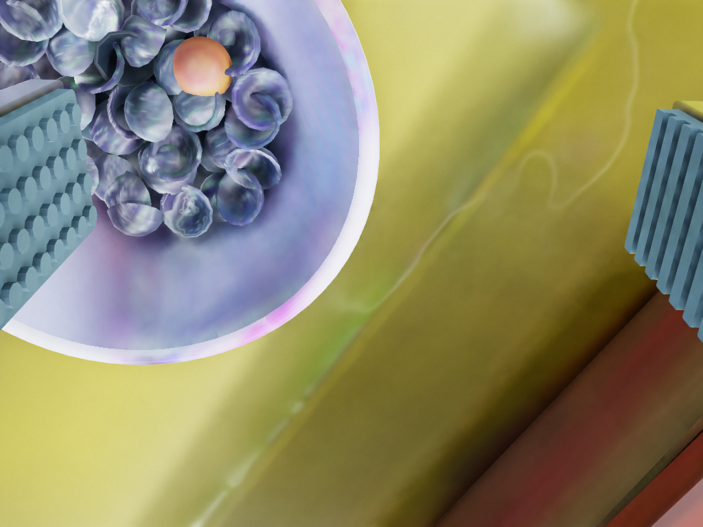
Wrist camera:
What's the depth of the point at (x=671, y=268) in this frame in millimeters? Maybe 88 millimeters.
For this image, determine the depth of the grey round shell at (x=189, y=216). Answer in millimeters. 197 millimeters or so.
Less than 70 millimeters from the camera: is that where the point at (x=65, y=224) is? Nope.
Would the point at (x=313, y=264) be more than 400 millimeters from the camera in this shot? Nope.
What is the depth value of the point at (x=227, y=402) in millimeters? The depth is 237 millimeters.
